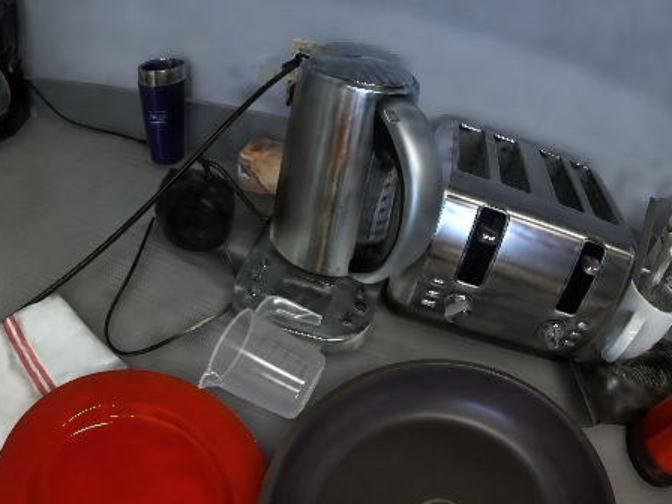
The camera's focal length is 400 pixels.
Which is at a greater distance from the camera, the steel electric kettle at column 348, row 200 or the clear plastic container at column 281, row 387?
steel electric kettle
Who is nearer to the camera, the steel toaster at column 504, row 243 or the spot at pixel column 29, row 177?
steel toaster at column 504, row 243
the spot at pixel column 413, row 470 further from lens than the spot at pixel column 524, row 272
no
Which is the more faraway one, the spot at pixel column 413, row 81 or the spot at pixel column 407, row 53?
spot at pixel column 407, row 53
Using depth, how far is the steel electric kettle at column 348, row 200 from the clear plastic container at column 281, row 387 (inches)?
7.7
